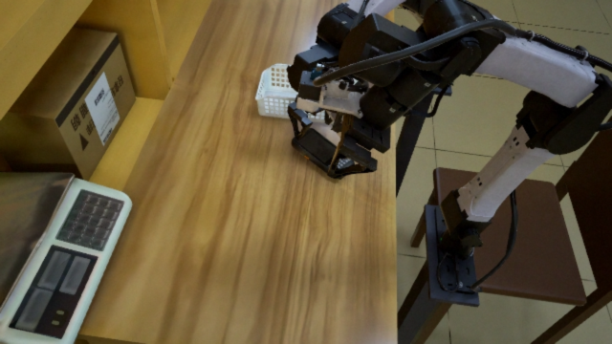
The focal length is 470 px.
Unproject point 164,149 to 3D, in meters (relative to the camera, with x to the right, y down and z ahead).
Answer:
(-0.329, -0.052, 1.095)

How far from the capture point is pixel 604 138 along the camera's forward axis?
1295 mm

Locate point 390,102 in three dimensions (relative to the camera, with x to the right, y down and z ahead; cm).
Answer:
(11.0, -9.0, 61.2)

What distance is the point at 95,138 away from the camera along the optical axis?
3.549 ft

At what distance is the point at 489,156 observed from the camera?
7.219 ft

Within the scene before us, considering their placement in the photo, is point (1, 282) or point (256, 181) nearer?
point (1, 282)

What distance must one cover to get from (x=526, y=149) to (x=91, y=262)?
768 millimetres

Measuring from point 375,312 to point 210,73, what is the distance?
2.546ft

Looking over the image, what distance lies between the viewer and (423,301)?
110.2 centimetres

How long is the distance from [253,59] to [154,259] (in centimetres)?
66.1

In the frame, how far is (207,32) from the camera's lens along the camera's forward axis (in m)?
1.402

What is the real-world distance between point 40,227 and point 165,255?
22.7 centimetres

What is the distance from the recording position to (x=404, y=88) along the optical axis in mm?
585

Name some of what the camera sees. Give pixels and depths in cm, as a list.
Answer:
- white plastic basket (276, 109): 120.4 cm

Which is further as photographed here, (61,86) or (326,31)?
(61,86)

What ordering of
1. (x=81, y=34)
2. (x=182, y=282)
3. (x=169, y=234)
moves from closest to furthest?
(x=182, y=282)
(x=169, y=234)
(x=81, y=34)

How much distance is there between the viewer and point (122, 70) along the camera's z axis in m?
1.163

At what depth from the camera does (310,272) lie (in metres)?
0.917
